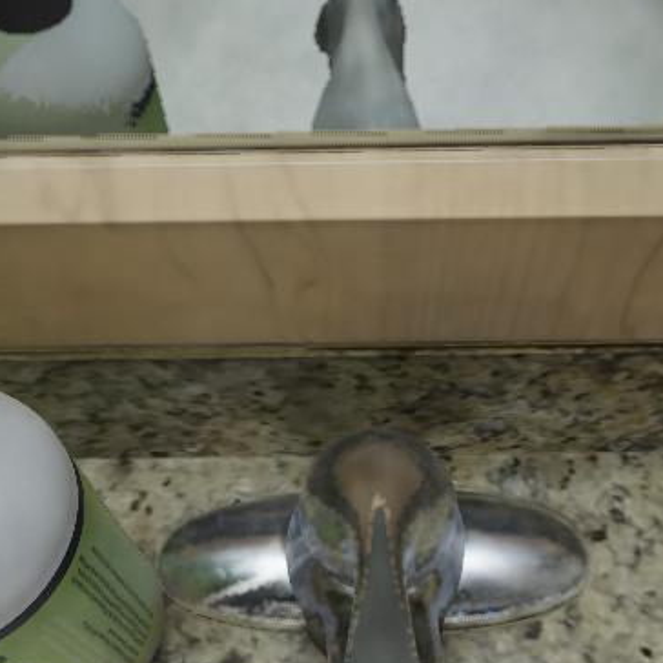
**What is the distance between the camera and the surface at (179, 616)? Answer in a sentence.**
The photo places the surface at (179, 616) at a depth of 27 cm.

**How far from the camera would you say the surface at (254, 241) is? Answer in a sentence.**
The distance from the camera to the surface at (254, 241) is 20 cm.

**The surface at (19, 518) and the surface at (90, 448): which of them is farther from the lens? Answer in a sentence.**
Depth comparison of the surface at (19, 518) and the surface at (90, 448): the farther is the surface at (90, 448).

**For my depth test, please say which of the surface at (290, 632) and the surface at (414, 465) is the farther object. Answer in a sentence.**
Measured from the camera, the farther of the surface at (290, 632) and the surface at (414, 465) is the surface at (290, 632).

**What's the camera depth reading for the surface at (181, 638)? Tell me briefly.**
The surface at (181, 638) sits 26 cm from the camera.

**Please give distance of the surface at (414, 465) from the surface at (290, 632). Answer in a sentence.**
Measured point to point, the surface at (414, 465) and the surface at (290, 632) are 11 cm apart.

